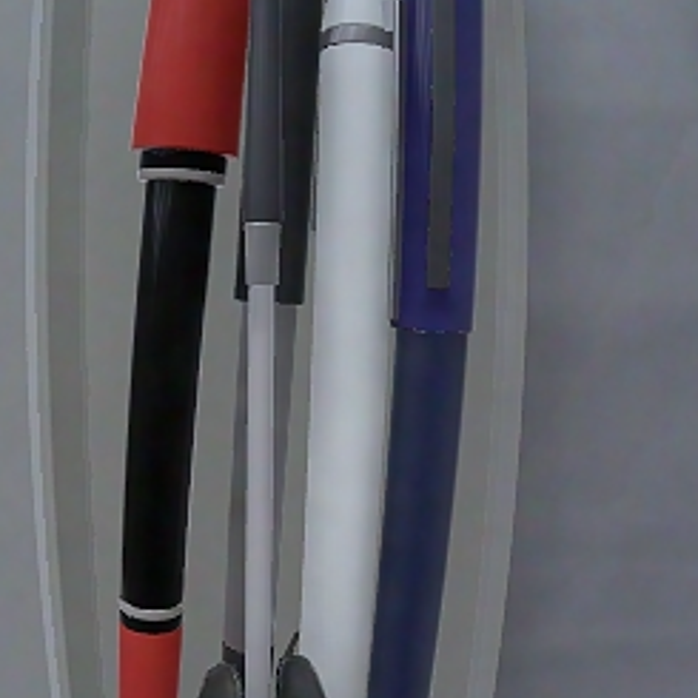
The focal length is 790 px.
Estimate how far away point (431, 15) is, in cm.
9.5
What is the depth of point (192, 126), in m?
0.100
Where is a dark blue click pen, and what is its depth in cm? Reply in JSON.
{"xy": [425, 289], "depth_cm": 10.3}
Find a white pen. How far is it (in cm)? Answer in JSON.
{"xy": [340, 579], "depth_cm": 11.4}
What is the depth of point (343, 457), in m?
0.110
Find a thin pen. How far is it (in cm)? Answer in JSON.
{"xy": [257, 611], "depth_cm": 10.4}
